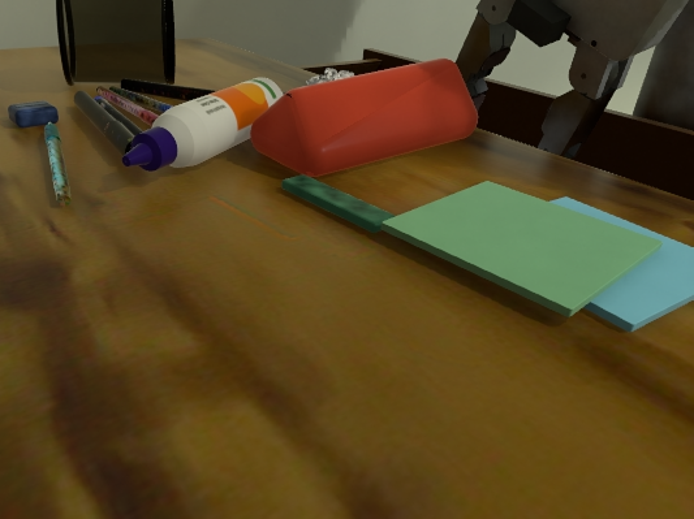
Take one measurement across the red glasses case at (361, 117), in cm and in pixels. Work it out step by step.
Physical span ≈ 5.8 cm
Edges: (351, 76), (373, 162)
Span in pixels = sqrt((373 - 351)^2 + (162 - 76)^2) = 89 px
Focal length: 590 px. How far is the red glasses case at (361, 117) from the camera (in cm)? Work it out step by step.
Depth = focal length * physical span / span in pixels = 590 * 5.8 / 89 = 38.4 cm
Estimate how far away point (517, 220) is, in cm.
29.6
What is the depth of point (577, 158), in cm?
65.4
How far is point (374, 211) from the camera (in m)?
0.303
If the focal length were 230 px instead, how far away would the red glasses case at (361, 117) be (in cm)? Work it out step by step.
Depth = focal length * physical span / span in pixels = 230 * 5.8 / 89 = 15.0 cm
